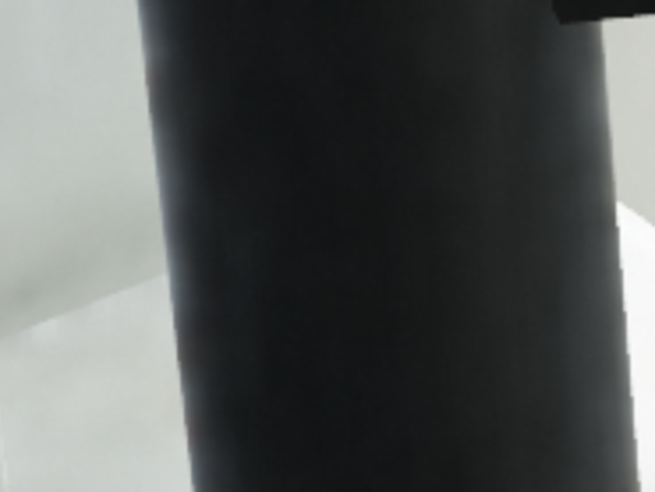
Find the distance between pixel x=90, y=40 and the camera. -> Approximately 58.5 inches.
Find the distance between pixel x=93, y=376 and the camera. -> Approximately 58.0 inches.
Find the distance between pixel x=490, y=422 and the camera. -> Approximately 18.6 inches.
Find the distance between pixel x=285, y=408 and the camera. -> Approximately 18.7 inches.
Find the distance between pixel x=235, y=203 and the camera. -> Approximately 18.5 inches.
